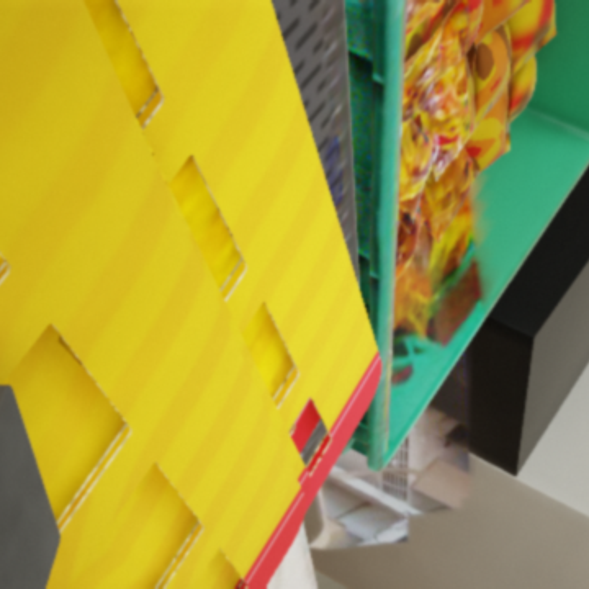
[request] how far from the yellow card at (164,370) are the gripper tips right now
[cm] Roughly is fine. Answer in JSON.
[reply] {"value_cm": 7}
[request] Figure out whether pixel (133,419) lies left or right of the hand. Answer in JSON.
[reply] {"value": "left"}
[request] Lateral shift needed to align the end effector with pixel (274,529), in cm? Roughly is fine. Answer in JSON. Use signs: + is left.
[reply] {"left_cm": 3}
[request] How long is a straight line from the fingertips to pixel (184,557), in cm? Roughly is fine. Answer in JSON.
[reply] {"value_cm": 12}
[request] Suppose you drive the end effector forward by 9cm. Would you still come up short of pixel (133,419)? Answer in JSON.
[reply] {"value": false}
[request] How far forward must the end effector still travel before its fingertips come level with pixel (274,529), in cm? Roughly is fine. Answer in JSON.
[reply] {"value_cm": 9}
